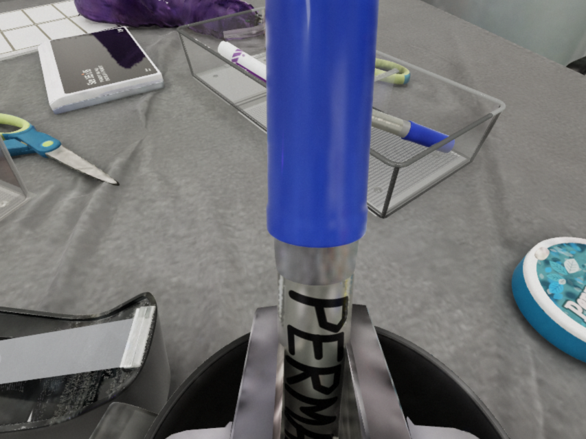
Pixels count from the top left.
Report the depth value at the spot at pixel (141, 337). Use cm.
13.3cm
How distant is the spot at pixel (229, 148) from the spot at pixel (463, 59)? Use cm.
34.9cm
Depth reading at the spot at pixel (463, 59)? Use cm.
46.7cm
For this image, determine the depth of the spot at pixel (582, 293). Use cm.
19.6cm
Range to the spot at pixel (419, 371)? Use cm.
9.2cm
